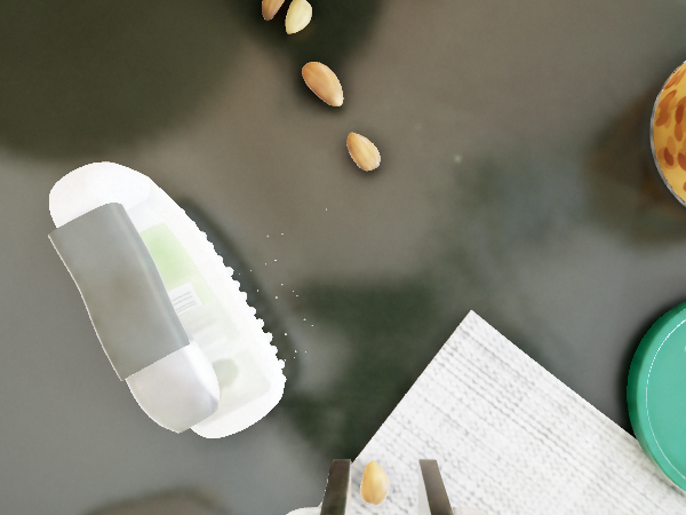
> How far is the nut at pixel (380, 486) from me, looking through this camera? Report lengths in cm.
16.6 centimetres
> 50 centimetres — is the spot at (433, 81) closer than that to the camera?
yes
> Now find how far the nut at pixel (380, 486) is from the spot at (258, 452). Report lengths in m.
0.053 metres
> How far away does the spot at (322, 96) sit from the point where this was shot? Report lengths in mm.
183 millimetres
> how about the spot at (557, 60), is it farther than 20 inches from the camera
no
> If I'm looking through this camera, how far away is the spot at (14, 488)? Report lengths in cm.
18.6 centimetres
